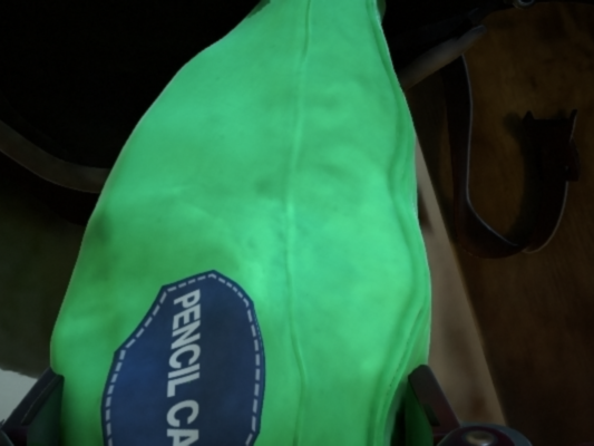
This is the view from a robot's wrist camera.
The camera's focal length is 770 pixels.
Operator: Give me the direct distance from pixel (101, 251) to pixel (297, 144).
Options: 5 cm | 3 cm
Robot: 5 cm
Operator: Give me the direct distance from pixel (451, 83) to pixel (1, 368).
Options: 59 cm | 96 cm | 23 cm | 37 cm
Robot: 23 cm
Operator: Give me the direct distance from pixel (560, 437) to pixel (536, 251).
Options: 9 cm | 16 cm
Robot: 9 cm
Operator: Which is at a greater distance from the camera, pixel (1, 368) or pixel (499, 331)?
Options: pixel (499, 331) | pixel (1, 368)
Robot: pixel (499, 331)
Operator: Give me the depth of pixel (536, 251).
Options: 18 cm | 38 cm | 8 cm
Robot: 38 cm
